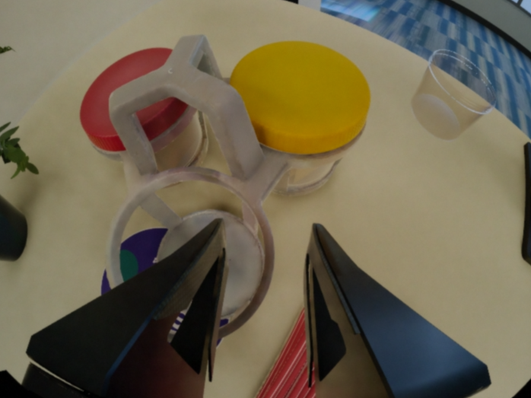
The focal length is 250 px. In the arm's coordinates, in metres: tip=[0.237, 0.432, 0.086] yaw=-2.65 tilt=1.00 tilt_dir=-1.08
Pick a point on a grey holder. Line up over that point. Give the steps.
Grey holder: at (255, 164)
Going straight down, the gripper lands at: (266, 244)
Offset right in the picture ≈ -0.008 m
Offset up in the picture ≈ 0.042 m
Picture right, in the arm's axes = (cos(yaw), sin(yaw)) = (cos(-2.65), sin(-2.65)) = (-0.882, -0.472)
Picture up, in the arm's axes = (-sin(yaw), cos(yaw)) = (0.472, -0.882)
Move = offset right * picture right + offset up * picture up = -0.008 * (-0.882, -0.472) + 0.042 * (0.472, -0.882) = (0.027, -0.033) m
New position = tip + move = (0.237, 0.432) + (0.027, -0.033) = (0.264, 0.399) m
Distance to move = sqrt(0.027^2 + (-0.033)^2) = 0.043 m
Lined up before the move (within 0.02 m)? 0.043 >= 0.02, so no
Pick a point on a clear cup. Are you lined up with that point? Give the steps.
Clear cup: at (448, 93)
Going straight down, the gripper lands at: (266, 244)
Offset right in the picture ≈ 0.162 m
Offset up in the picture ≈ 0.140 m
Picture right, in the arm's axes = (cos(yaw), sin(yaw)) = (cos(-2.65), sin(-2.65)) = (-0.882, -0.472)
Picture up, in the arm's axes = (-sin(yaw), cos(yaw)) = (0.472, -0.882)
Move = offset right * picture right + offset up * picture up = 0.162 * (-0.882, -0.472) + 0.140 * (0.472, -0.882) = (-0.077, -0.200) m
New position = tip + move = (0.237, 0.432) + (-0.077, -0.200) = (0.160, 0.232) m
Distance to move = sqrt((-0.077)^2 + (-0.200)^2) = 0.214 m
Lined up (within 0.02 m)? 0.214 >= 0.02, so no
